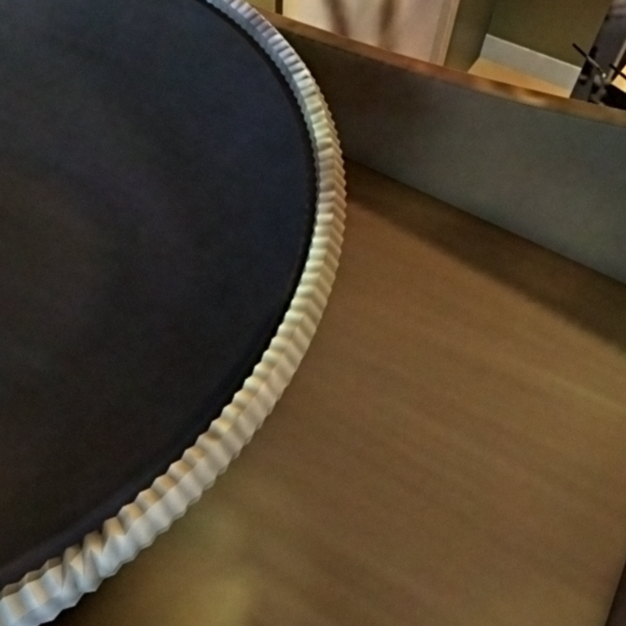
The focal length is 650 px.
Which sits closer to the camera, point x=220, y=396 or point x=337, y=508, in this frame?
Answer: Point x=220, y=396.
Check whether the distance from the camera to point x=198, y=331 is below 30 centimeters. Write 1 for yes and 0 for no.
Answer: 1
Distance of point x=198, y=347 from the lens?
Answer: Around 16.9 centimeters.
How far does point x=429, y=558 lie from the point of view of this shot?
Answer: Around 17.4 centimeters.
Can you tell me which is farther away, point x=284, y=340 or point x=354, y=7?
Answer: Point x=354, y=7.
Estimate how far point x=354, y=7 lies from point x=284, y=340 in the physical scene.
Answer: Around 132.3 centimeters.
